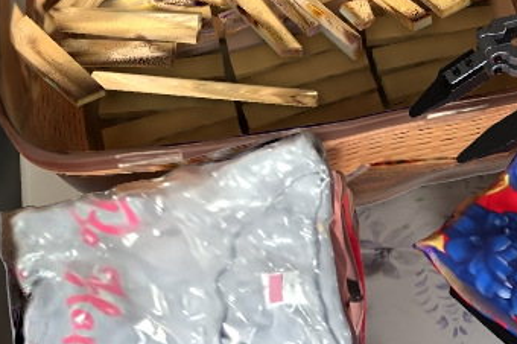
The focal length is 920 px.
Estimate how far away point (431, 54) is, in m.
0.92
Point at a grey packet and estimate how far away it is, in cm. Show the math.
Position in the image: (137, 288)
Edge pixels: (12, 335), (338, 292)
Size in pixels = √((338 - 12)² + (335 - 292)²) = 329 px
Actual size ≈ 24.3 cm
Distance = focal length × actual size / size in pixels = 920 × 24.3 / 329 = 68.0 cm
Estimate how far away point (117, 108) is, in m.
0.91
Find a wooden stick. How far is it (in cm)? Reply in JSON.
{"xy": [310, 95], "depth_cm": 88.7}
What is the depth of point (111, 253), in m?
0.71
